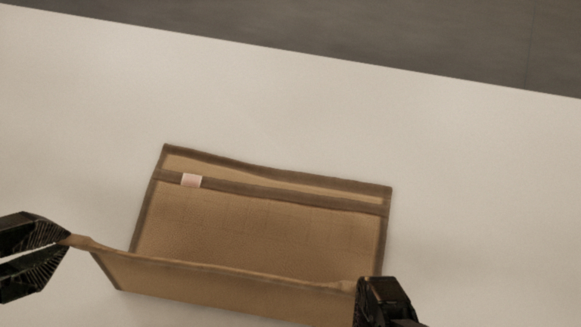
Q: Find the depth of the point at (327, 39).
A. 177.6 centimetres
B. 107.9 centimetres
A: A. 177.6 centimetres
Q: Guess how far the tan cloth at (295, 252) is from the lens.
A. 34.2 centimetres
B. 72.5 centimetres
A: B. 72.5 centimetres
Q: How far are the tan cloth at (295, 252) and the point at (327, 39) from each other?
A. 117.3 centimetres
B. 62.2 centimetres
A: A. 117.3 centimetres
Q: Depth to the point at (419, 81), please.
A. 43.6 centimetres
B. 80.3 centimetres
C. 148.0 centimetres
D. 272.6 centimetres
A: B. 80.3 centimetres
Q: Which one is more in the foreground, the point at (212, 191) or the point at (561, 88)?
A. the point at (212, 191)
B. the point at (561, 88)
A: A. the point at (212, 191)
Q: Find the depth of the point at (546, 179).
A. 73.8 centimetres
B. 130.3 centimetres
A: A. 73.8 centimetres
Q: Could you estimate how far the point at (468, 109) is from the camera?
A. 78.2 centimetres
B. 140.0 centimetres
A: A. 78.2 centimetres
